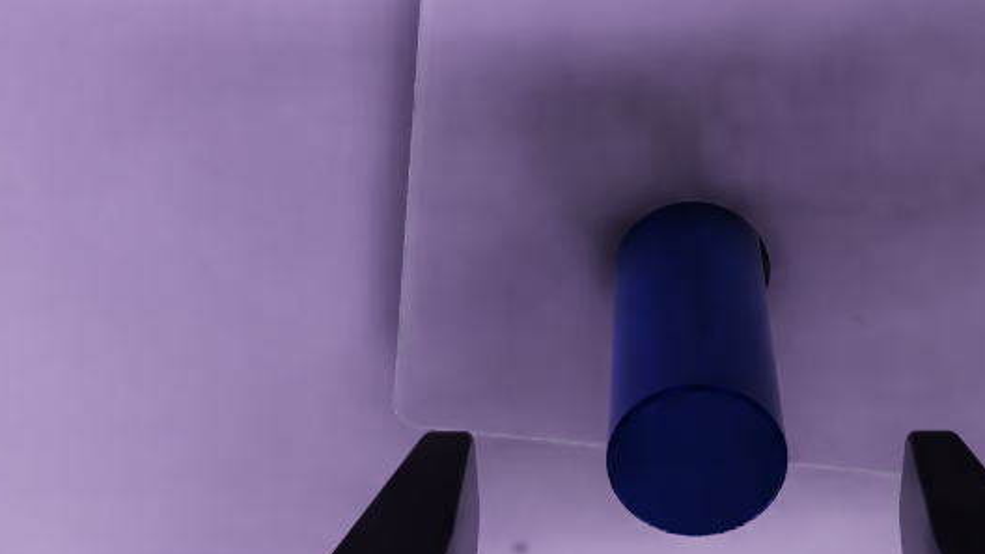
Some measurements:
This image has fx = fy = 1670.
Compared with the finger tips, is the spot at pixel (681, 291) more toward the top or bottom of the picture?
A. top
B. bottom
A. top
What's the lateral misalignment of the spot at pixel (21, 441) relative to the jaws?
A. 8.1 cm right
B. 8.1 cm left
B. 8.1 cm left
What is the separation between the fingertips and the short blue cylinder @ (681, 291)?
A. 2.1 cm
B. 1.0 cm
A. 2.1 cm
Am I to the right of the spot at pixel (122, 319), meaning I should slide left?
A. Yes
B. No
A. Yes
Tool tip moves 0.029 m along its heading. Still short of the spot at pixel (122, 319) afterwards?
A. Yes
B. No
A. Yes
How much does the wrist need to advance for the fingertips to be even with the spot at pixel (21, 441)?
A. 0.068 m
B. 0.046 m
B. 0.046 m
